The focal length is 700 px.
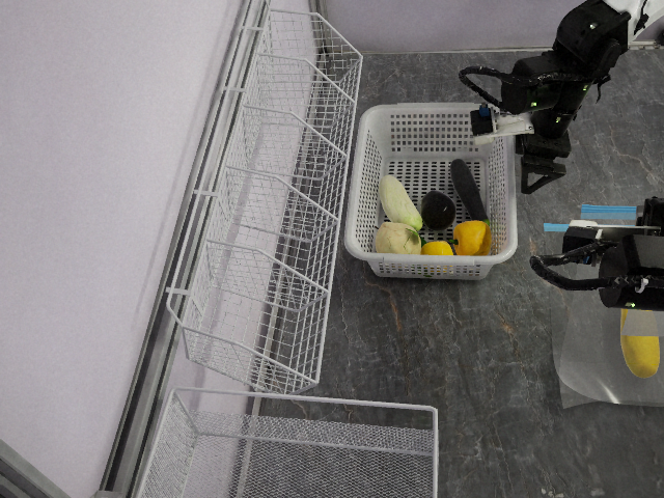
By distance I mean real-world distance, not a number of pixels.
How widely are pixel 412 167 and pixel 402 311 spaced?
313 millimetres

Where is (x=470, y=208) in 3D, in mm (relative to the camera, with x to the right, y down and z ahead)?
(241, -71, 1224)

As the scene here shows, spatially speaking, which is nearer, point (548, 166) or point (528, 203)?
point (548, 166)

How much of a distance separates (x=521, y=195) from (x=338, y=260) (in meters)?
0.351

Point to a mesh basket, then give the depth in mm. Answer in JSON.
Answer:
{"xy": [177, 404], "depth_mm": 699}

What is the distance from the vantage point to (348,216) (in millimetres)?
1139

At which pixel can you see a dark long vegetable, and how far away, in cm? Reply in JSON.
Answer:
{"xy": [467, 183], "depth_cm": 124.7}

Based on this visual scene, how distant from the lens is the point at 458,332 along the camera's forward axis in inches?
43.83

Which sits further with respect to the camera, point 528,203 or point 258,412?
point 528,203

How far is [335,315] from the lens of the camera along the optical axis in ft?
3.796

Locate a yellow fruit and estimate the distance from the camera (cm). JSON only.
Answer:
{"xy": [480, 241], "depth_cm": 114.2}

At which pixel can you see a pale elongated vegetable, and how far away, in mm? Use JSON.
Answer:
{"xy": [392, 193], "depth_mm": 1239}

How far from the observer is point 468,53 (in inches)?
59.76

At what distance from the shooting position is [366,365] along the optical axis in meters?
1.097

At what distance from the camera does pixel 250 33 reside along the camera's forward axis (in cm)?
98.8

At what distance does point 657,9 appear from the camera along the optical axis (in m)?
0.937

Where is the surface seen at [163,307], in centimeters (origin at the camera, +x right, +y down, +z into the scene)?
(-17.8, 6.2, 74.3)

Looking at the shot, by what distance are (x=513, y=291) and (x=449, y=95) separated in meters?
0.487

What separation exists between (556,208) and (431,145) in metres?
0.255

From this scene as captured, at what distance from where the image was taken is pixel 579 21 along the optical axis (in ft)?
3.069

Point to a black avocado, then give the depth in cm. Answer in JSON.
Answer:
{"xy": [435, 200], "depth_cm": 120.0}

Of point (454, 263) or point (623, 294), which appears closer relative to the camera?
point (623, 294)

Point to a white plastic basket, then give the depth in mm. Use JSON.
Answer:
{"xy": [380, 120], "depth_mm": 1299}
